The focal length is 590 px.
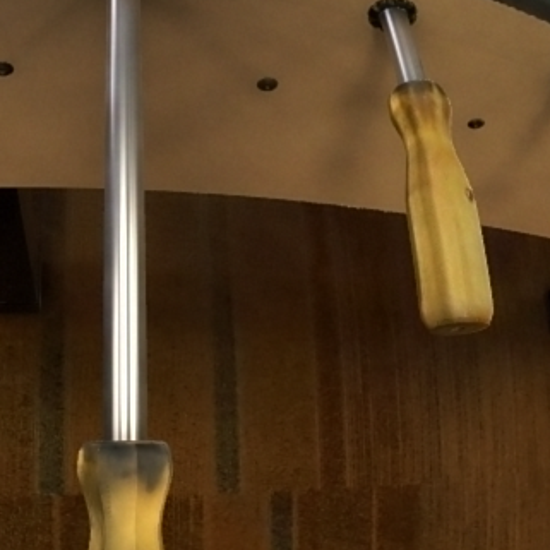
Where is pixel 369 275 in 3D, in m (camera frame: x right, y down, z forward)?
(0.198, -0.003, 1.224)

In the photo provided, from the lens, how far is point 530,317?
4.454 feet

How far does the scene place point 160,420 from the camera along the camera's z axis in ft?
3.234

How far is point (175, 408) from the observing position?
1.002 m

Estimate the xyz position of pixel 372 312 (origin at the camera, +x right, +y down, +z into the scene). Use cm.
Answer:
(20.2, 7.3, 119.9)

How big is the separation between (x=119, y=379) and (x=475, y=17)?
287 mm

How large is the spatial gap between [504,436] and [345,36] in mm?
1127

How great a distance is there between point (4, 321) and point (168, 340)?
299 millimetres

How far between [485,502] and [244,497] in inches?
22.12

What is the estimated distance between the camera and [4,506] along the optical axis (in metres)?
0.847

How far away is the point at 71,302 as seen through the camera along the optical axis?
39.27 inches

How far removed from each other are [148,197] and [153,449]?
3.181ft

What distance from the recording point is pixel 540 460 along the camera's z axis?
1254mm

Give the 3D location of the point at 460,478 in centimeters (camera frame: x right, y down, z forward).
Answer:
(41.1, 40.9, 116.0)

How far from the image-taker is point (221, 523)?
3.170 ft

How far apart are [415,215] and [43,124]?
0.267 metres

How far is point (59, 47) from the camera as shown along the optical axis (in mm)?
312

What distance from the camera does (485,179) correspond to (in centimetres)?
52.4
